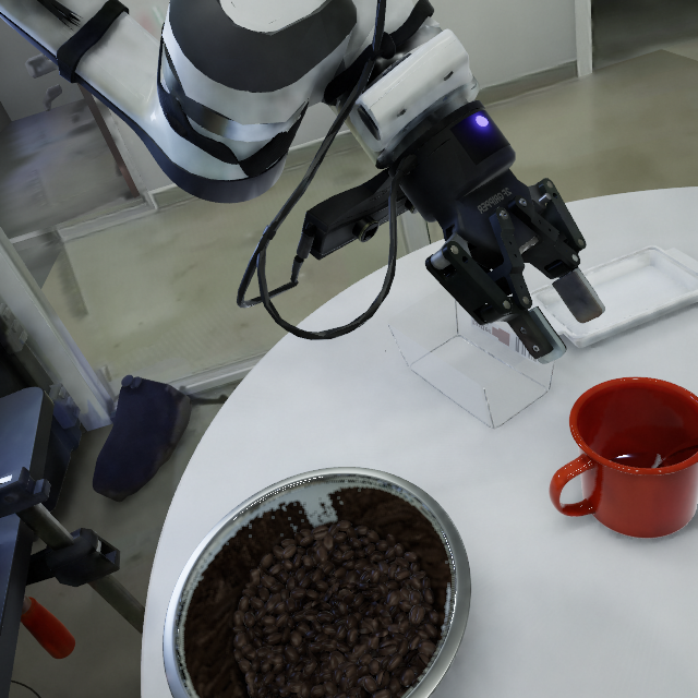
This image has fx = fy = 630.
Relative to the camera, the backpack at (144, 446) is deeper than the silver bowl at (201, 612) by 124.1 centimeters.
Looking through the camera, the point at (91, 411) is about 193.4 centimeters away.
Of the two, the point at (653, 357) and the point at (460, 63), the one nearest the camera is the point at (460, 63).
The actual distance between the silver bowl at (201, 612) and the backpack at (144, 446) is close to 132.0 centimeters.
The estimated depth of the point at (549, 692) from the camera is 38.8 centimeters.
Of the point at (422, 23) and the point at (22, 520), the one in front from the camera's view is the point at (422, 23).
The z-distance from the camera to the point at (81, 565) is 51.5 centimeters.
